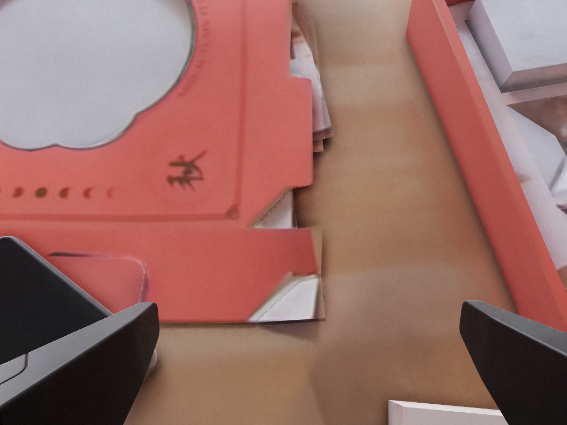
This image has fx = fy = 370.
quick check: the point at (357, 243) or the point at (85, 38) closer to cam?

Should be the point at (357, 243).

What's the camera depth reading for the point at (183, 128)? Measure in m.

Roughly 0.318m from the viewpoint.

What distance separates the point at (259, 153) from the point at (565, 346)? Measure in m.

Approximately 0.263m.

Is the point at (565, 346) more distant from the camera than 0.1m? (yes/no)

No.

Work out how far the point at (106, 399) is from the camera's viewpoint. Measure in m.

About 0.079m.

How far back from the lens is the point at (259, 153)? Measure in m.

Looks like 0.312m.

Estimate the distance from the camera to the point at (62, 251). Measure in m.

It's 0.296m away.

